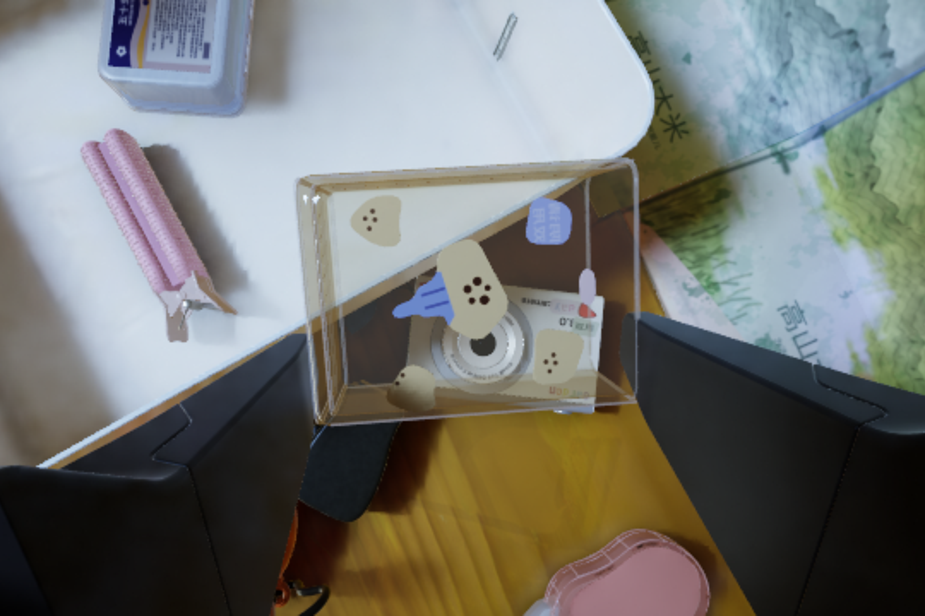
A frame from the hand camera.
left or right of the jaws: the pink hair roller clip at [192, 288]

left

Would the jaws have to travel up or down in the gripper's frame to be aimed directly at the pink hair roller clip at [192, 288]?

down

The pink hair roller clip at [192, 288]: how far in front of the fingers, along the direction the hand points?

0.143 m

